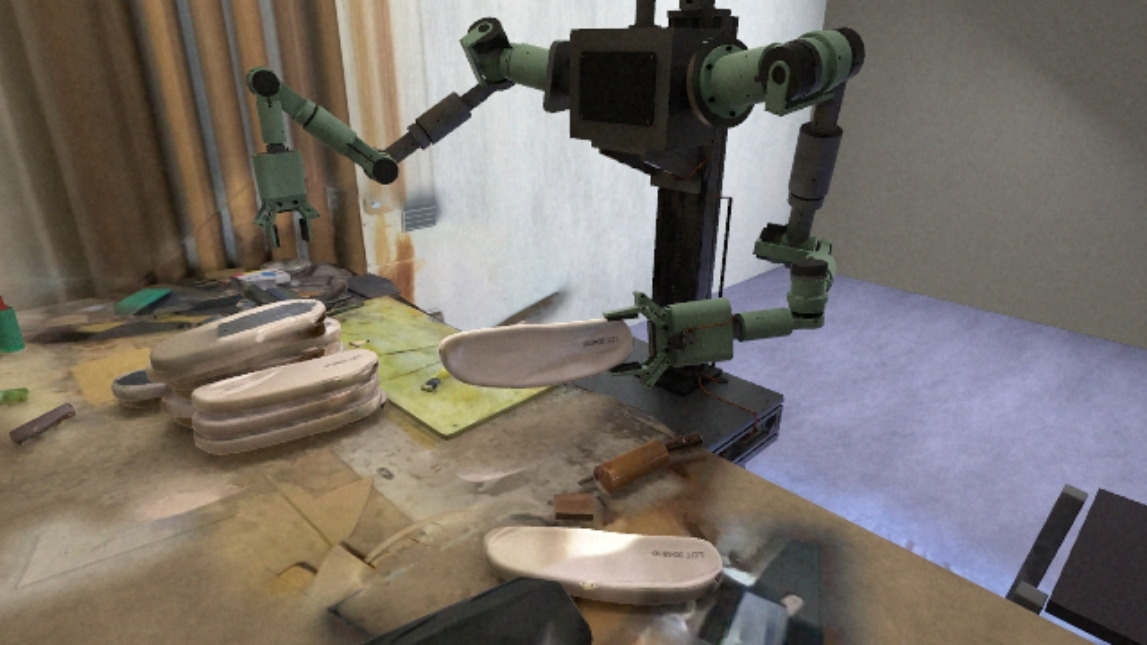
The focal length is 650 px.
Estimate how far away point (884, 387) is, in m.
2.560
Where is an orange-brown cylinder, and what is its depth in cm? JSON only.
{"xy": [615, 481], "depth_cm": 85.6}
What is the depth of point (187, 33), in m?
1.547
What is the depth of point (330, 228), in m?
1.941
